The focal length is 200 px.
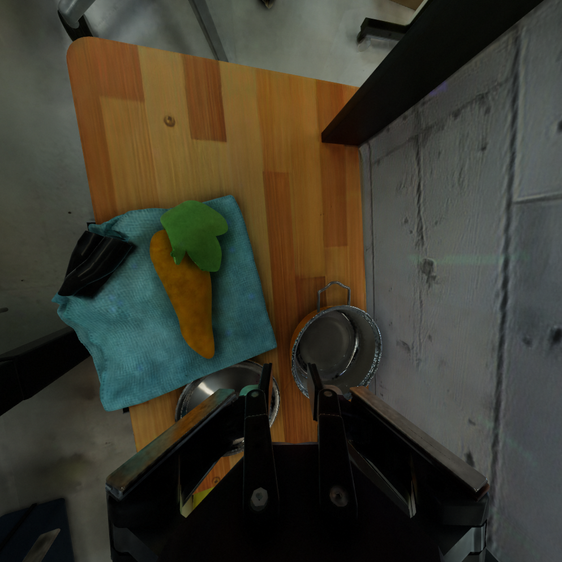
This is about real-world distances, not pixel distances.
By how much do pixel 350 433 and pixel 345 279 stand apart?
0.472ft

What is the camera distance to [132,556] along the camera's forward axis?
0.067m

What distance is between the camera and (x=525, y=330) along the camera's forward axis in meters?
0.111

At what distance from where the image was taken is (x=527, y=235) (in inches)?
4.15

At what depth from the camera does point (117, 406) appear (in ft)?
0.516

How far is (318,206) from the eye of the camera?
20.3cm

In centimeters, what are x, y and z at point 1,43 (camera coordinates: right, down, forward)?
(-74.3, -63.1, 52.7)

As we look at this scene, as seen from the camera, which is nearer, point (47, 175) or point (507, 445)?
point (507, 445)

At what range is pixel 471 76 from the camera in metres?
0.119

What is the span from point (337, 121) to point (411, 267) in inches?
5.72

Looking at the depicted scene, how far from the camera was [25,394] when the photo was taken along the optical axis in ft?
1.025

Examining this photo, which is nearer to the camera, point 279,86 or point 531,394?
point 531,394

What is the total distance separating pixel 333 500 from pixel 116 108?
0.861 feet

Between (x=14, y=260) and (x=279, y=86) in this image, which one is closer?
(x=279, y=86)

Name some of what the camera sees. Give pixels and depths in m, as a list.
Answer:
- orange toy vegetable (192,231): 0.134 m

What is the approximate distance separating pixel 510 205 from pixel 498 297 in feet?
0.177

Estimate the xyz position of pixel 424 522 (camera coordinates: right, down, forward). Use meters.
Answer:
(0.049, 0.082, 0.067)

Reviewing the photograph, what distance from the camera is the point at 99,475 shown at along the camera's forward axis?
688 mm
